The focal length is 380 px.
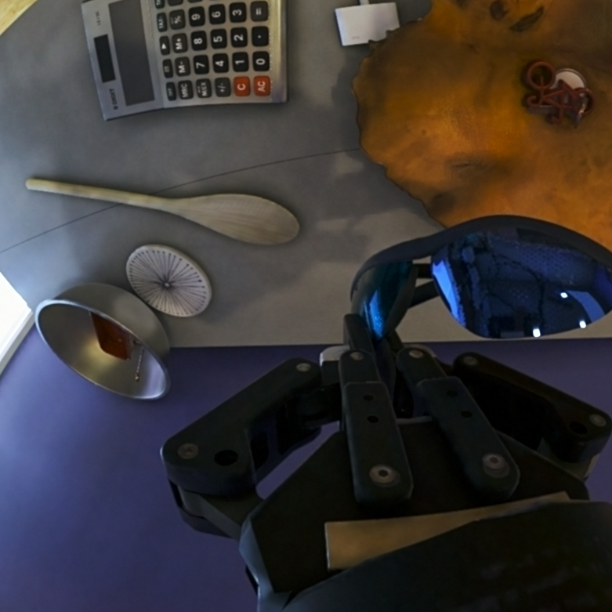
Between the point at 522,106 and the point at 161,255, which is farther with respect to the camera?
the point at 161,255

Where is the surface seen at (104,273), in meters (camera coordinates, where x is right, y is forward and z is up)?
(-0.245, 0.417, 0.044)

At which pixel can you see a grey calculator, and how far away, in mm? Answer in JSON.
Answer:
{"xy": [223, 51], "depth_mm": 212}

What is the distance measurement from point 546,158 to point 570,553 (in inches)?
10.76

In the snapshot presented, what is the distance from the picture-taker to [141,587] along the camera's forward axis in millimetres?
286

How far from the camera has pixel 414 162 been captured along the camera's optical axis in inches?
9.01

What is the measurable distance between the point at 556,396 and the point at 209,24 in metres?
0.27

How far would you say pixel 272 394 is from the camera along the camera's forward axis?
104 mm

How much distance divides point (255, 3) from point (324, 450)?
0.25 meters

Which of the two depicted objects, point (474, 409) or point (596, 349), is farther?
point (596, 349)

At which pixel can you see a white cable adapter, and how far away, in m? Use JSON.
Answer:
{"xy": [369, 17], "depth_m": 0.188}

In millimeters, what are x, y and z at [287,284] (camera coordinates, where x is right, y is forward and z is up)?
(-18, 379, 22)

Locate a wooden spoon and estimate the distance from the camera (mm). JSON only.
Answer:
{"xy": [224, 211], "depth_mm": 320}

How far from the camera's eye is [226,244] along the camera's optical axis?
35.6cm

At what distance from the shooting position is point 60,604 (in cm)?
27.6

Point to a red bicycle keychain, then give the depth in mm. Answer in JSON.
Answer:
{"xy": [564, 99], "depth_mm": 187}

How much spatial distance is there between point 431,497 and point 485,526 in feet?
0.12

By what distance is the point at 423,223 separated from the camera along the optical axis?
299 mm

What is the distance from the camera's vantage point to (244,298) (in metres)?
0.41

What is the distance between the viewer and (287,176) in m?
0.29

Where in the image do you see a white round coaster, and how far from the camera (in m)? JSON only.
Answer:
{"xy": [172, 269], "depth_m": 0.383}

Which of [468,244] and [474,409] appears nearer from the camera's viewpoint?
[474,409]
